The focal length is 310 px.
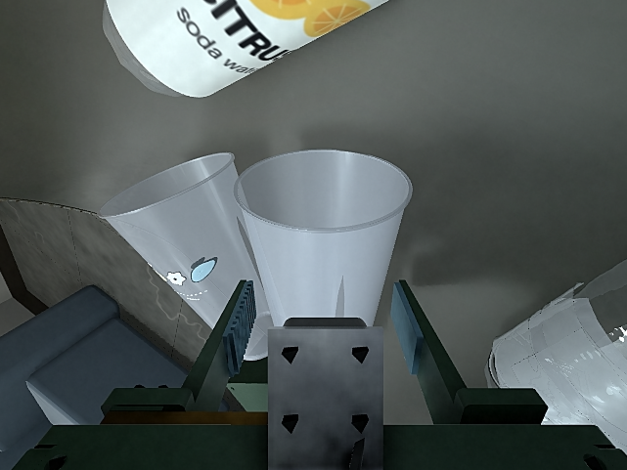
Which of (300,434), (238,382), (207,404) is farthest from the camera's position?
(238,382)

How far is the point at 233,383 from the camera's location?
0.791 metres

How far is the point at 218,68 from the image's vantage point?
0.137 metres

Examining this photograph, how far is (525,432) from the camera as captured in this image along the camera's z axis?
8.0 cm

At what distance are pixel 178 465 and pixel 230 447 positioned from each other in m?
0.012

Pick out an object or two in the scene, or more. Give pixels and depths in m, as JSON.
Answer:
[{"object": "plain frosted plastic cup", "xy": [339, 210], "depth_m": 0.193}]

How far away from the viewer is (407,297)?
0.509 ft

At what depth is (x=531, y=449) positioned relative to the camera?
7.5 centimetres

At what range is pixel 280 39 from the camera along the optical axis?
0.399 ft

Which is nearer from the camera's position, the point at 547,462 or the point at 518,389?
the point at 547,462

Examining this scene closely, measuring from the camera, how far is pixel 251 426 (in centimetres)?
8.3

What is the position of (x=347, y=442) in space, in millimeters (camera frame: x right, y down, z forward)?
(8, 49, 70)

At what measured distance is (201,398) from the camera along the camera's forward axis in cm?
10.6

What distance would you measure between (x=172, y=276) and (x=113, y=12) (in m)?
0.127

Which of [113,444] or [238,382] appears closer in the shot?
[113,444]

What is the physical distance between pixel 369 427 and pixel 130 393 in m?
0.076

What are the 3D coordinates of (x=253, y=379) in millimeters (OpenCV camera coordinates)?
(-147, 365, 753)
